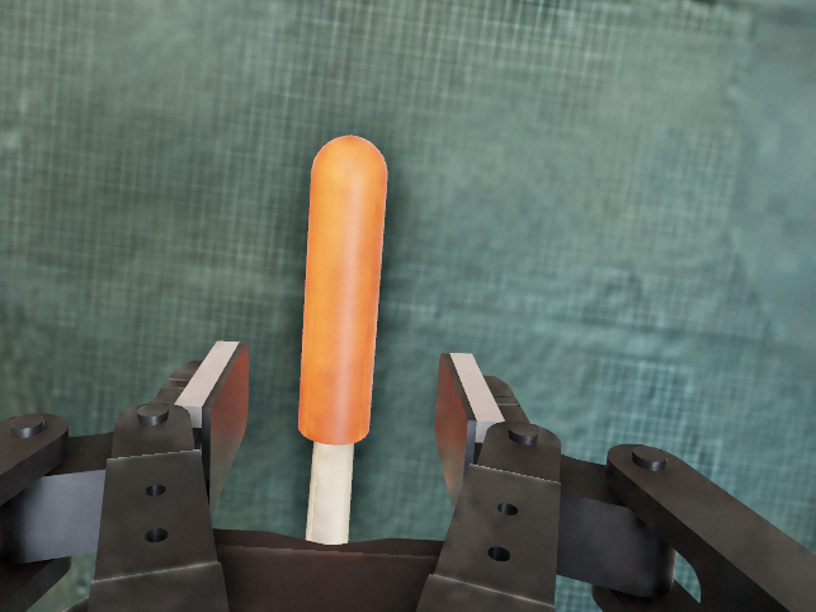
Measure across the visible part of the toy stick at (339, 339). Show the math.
Real span ≈ 1.8 cm
Endpoints: (302, 337), (375, 342)
Span in the image = sqrt((375 - 302)^2 + (342 - 337)^2) = 73 px
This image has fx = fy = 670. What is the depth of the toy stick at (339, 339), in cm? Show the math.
Distance from the camera = focal length * real span / span in the image = 670 * 1.8 / 73 = 16.5 cm
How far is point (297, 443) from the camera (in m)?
0.189
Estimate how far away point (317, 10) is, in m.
0.168
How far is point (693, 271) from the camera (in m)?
0.179
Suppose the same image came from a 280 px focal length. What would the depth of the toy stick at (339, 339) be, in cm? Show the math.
Distance from the camera = focal length * real span / span in the image = 280 * 1.8 / 73 = 6.9 cm
